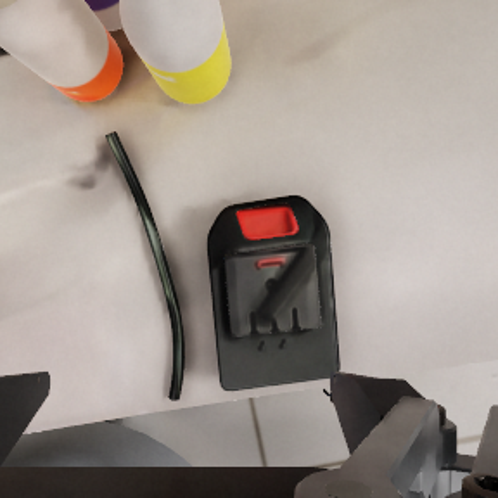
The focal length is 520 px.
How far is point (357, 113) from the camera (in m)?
0.333
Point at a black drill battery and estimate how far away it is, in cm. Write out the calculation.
Position in the image: (284, 248)
Endpoints: (264, 198), (281, 385)
Size in the image = √((281 − 264)² + (385 − 198)²) = 188 px
Physical size ≈ 10.9 cm
Depth = focal length × physical size / size in the image = 520 × 10.9 / 188 = 30.1 cm
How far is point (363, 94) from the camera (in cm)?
33.3
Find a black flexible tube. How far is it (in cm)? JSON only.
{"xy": [144, 206], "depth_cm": 33.4}
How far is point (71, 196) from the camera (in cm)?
34.4
